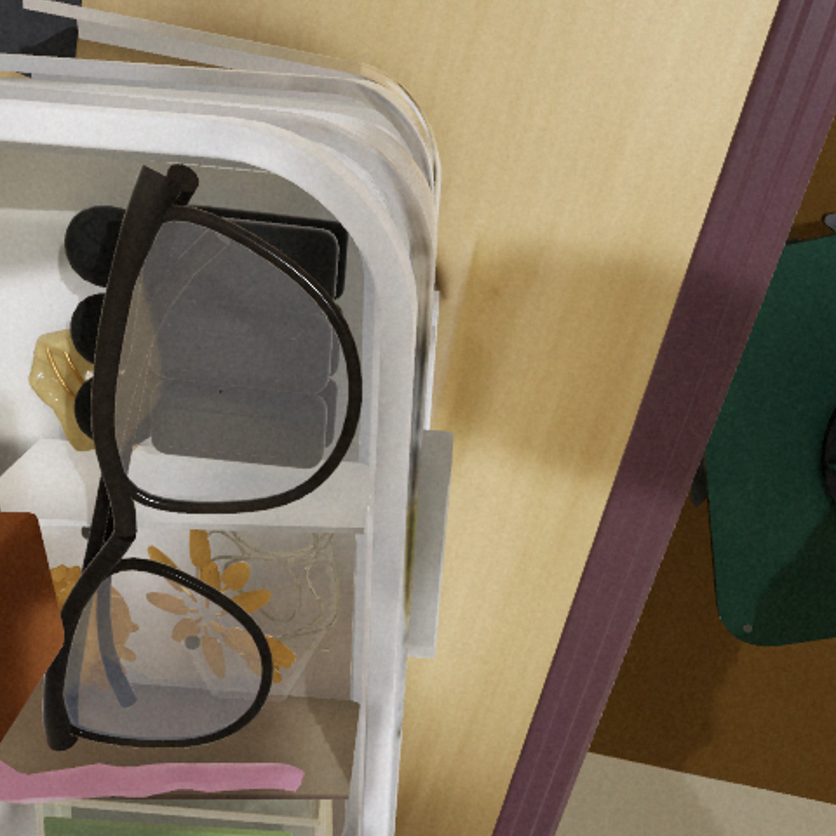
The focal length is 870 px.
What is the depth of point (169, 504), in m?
0.17
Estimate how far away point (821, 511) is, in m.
1.00
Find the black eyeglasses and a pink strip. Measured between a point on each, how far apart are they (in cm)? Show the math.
Black eyeglasses: at (260, 317), depth: about 15.2 cm
Pink strip: at (84, 777), depth: about 22.3 cm
Offset across the image: about 11.9 cm
Depth offset = 22.3 - 15.2 = 7.1 cm
Total distance = sqrt(offset across the image^2 + depth offset^2) = sqrt(11.9^2 + 7.1^2) = 13.9 cm
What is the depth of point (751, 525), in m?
1.01
